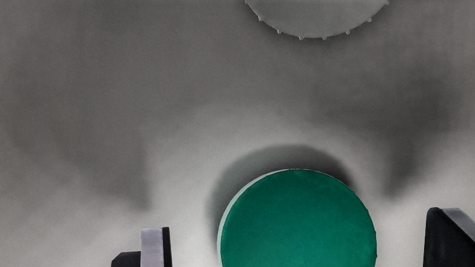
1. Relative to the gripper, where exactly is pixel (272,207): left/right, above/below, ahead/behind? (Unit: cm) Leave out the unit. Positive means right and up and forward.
[-0.4, 0.6, 1.2]
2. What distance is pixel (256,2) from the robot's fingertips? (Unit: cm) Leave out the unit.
6.1
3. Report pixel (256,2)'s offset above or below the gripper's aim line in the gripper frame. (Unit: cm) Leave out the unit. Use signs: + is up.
5.8
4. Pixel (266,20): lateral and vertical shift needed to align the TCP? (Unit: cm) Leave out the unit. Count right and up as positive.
[-0.6, 5.4]
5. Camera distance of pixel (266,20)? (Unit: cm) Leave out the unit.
16.5
